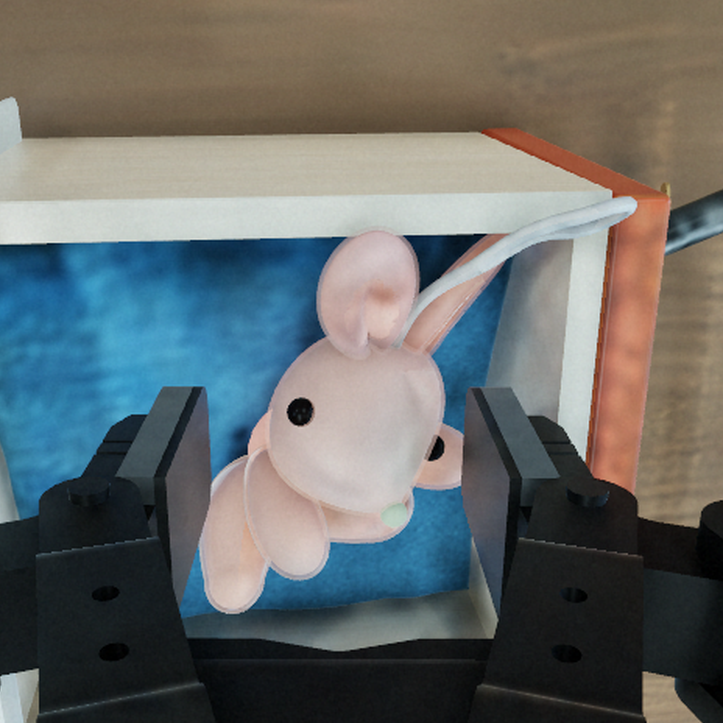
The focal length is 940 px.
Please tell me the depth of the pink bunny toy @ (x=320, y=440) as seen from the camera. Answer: About 0.155 meters from the camera.
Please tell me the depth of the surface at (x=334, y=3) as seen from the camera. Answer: About 0.214 meters from the camera.
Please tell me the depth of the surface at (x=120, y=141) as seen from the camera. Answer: About 0.210 meters from the camera.
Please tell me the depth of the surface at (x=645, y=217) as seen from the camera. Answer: About 0.150 meters from the camera.
